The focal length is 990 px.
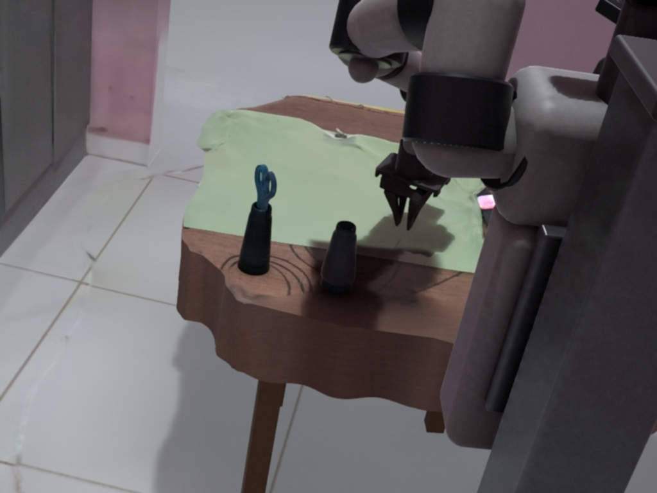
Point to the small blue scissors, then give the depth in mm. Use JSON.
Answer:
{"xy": [261, 186], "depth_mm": 1374}

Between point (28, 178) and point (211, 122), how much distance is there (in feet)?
2.90

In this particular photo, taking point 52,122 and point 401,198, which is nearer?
point 401,198

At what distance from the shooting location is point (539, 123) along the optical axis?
876 mm

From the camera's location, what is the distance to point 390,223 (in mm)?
1606

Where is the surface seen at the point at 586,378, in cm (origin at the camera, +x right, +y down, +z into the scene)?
(22.0, 11.2, 84.5)

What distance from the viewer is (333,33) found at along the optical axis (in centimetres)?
112.6

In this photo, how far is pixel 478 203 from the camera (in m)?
1.67

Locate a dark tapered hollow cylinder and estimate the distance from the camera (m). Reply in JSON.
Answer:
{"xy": [336, 275], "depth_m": 1.400}

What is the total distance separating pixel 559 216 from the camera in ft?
3.03

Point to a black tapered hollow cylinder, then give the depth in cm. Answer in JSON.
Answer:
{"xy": [258, 266], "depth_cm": 142.1}

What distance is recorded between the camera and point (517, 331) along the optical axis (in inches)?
38.01

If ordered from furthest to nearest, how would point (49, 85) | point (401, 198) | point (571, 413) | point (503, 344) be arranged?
point (49, 85) > point (401, 198) > point (503, 344) > point (571, 413)

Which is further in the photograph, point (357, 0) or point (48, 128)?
point (48, 128)

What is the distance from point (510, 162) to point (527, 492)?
0.31 meters

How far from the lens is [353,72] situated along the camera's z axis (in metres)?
1.13

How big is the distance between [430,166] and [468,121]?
2.32 inches

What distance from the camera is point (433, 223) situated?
1.63 meters

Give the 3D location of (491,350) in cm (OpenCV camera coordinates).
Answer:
(16.4, 10.5, 100.1)

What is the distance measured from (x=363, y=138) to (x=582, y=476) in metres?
1.04
